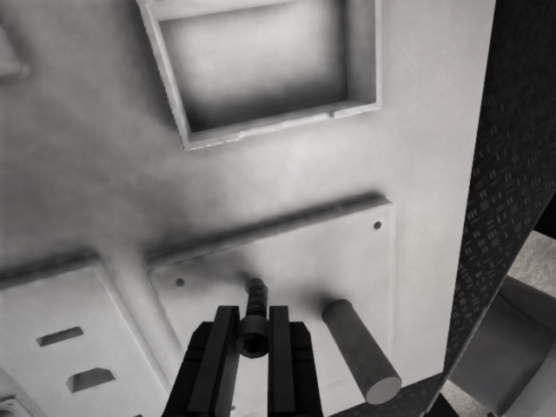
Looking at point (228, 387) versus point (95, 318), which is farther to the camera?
point (95, 318)

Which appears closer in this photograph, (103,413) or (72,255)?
(72,255)

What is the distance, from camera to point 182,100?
95mm

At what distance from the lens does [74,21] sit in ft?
0.26

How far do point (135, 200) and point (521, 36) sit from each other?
0.18 metres

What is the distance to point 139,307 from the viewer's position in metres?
0.12

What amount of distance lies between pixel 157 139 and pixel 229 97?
3.0 centimetres

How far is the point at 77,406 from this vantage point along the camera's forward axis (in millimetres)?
126

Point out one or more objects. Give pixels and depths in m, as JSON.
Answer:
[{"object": "gray peg", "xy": [360, 363], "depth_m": 0.110}, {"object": "dark socket-head screw", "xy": [257, 347], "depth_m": 0.098}]

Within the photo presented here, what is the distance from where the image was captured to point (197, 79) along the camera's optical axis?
0.09 meters

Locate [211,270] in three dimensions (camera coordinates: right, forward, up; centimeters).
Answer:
(-2.8, 11.5, -2.6)

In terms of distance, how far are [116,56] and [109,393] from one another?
14.3 cm

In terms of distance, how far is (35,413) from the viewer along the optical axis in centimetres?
13.2

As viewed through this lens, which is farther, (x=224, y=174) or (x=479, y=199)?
(x=479, y=199)

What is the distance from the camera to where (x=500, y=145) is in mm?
146

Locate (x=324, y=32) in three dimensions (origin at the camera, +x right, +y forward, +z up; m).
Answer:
(0.016, 0.097, 0.062)

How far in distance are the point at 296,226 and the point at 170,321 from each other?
6.9 centimetres

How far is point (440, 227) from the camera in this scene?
0.15 m
